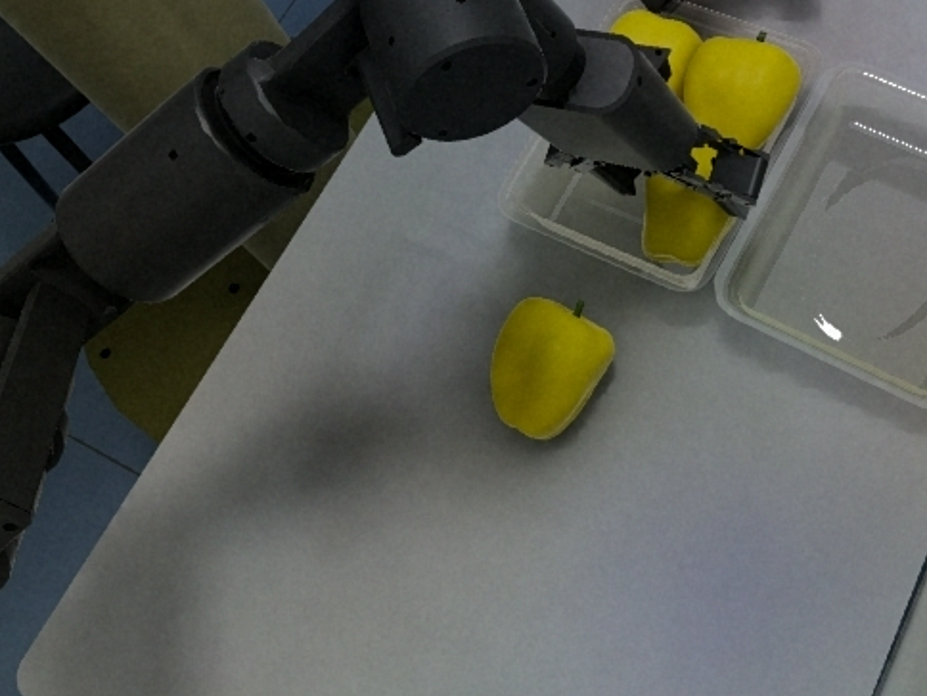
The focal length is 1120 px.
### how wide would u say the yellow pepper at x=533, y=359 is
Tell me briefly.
roughly 7.2 cm

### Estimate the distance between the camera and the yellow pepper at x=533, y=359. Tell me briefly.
Depth: 70.2 cm.

